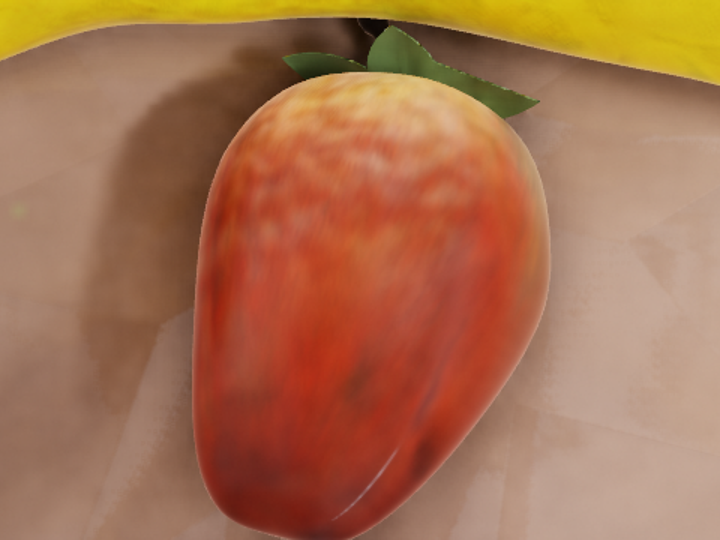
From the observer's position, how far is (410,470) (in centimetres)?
11.4

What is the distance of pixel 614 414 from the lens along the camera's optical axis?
150 mm

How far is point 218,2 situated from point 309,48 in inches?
1.08

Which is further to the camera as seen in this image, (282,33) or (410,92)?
(282,33)

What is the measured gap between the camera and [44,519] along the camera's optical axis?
0.143 m

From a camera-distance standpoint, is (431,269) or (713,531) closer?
(431,269)

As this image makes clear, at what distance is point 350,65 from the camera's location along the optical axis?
14.8 cm

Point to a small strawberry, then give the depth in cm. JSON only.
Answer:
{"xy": [321, 252], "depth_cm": 12.0}

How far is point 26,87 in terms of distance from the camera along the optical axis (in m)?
0.158

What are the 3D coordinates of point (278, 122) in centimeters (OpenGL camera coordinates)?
(-1.2, 2.1, -13.1)

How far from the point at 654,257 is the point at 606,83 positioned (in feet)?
0.104

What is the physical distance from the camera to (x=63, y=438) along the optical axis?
0.488ft

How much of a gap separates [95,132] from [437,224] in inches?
2.86

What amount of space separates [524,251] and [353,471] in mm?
38

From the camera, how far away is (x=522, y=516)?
14.7 centimetres

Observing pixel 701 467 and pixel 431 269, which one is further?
pixel 701 467

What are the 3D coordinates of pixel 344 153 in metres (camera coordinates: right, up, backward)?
(-0.002, 0.016, -0.123)

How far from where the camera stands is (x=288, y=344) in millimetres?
116
